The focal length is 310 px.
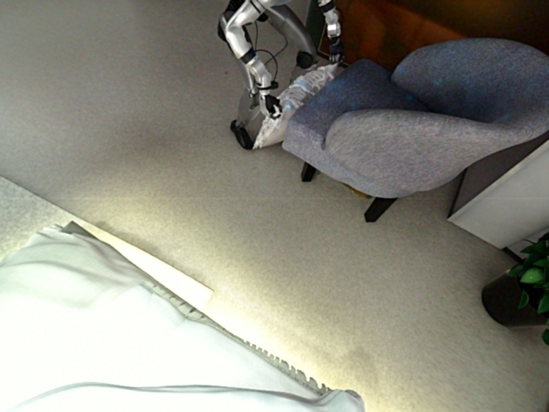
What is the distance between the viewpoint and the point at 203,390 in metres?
0.724

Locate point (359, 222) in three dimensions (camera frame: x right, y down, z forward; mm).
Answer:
(426, 84, 1565)

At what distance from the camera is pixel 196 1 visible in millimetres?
2379

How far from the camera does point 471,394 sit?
123.0 cm

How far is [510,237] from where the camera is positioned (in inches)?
59.77

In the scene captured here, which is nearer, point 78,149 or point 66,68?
point 78,149

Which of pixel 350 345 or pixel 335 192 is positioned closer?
pixel 350 345

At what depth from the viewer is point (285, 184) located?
162.3 cm

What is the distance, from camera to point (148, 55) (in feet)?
6.518

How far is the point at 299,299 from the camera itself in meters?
1.328

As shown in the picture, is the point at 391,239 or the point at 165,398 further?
the point at 391,239

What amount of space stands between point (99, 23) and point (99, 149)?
1.086 meters

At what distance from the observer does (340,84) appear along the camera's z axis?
1.425m

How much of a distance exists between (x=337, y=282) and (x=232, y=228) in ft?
1.747

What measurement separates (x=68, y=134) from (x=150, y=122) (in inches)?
15.61

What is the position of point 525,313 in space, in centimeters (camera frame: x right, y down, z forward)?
(98.4, 42.1, 122.9)

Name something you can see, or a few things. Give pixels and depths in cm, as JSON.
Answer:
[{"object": "grey sofa chair", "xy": [389, 141], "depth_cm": 100.4}]

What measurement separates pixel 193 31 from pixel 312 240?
1.715 m
